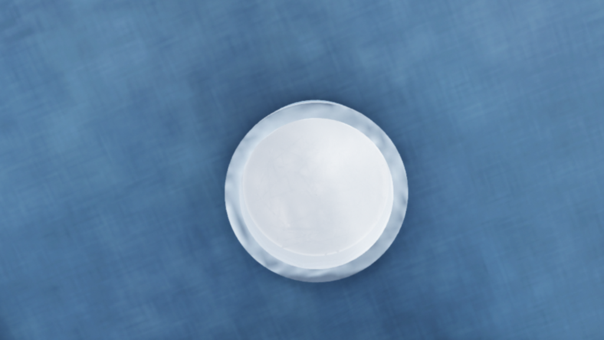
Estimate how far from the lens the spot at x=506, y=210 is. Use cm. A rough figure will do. 24 centimeters
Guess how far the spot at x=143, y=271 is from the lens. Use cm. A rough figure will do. 25 centimeters
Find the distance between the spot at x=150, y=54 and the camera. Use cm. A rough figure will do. 23 centimeters
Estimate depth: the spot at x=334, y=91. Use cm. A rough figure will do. 23 centimeters
